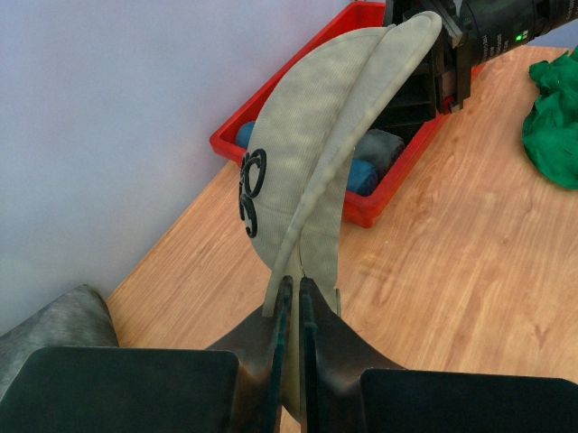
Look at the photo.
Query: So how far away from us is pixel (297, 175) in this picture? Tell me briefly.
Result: 6.3 inches from the camera.
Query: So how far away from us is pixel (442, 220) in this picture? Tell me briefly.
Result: 18.2 inches from the camera.
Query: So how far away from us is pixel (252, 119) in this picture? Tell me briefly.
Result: 23.2 inches from the camera.
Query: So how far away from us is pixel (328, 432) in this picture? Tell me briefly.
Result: 2.3 inches from the camera.
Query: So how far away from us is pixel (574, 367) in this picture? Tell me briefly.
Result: 13.2 inches from the camera.
